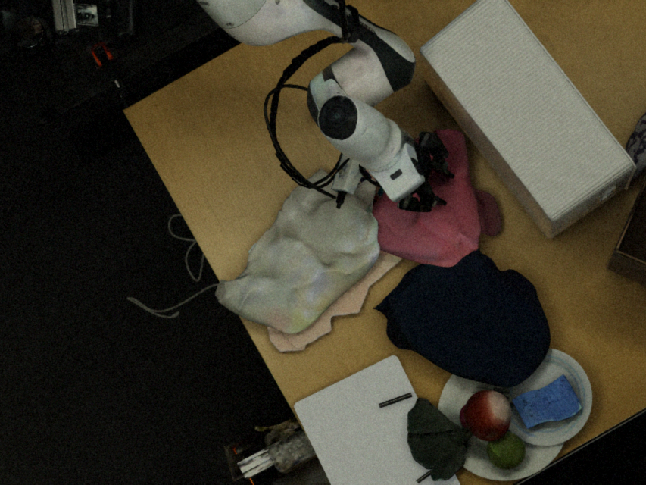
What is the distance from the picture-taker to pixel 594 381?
356.8 centimetres

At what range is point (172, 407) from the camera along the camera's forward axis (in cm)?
434.1

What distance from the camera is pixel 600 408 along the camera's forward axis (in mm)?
3561

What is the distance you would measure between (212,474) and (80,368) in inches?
14.03

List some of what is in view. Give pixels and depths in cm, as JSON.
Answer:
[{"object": "blue sponge", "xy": [530, 407], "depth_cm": 353.7}, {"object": "large white box", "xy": [549, 180], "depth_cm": 334.1}, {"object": "navy blue cloth", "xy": [422, 317], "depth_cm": 351.8}, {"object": "green round fruit", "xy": [507, 459], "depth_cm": 350.0}]

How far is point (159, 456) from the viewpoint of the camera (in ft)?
14.201

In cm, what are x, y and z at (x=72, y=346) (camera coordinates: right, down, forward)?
(-52.8, 21.9, 437.0)

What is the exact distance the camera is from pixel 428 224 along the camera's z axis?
138.58 inches

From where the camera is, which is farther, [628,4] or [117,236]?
[117,236]

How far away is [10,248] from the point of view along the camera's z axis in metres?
4.406

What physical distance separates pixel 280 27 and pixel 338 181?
34.8cm

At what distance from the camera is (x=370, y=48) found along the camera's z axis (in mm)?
3268

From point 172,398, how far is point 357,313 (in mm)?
852

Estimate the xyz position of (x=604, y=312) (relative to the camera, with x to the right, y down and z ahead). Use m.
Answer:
(0.486, 0.121, 3.583)

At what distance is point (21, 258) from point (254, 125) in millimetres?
935

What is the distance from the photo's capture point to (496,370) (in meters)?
3.511

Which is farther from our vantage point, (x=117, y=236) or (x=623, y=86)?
(x=117, y=236)

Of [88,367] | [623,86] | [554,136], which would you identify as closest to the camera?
[554,136]
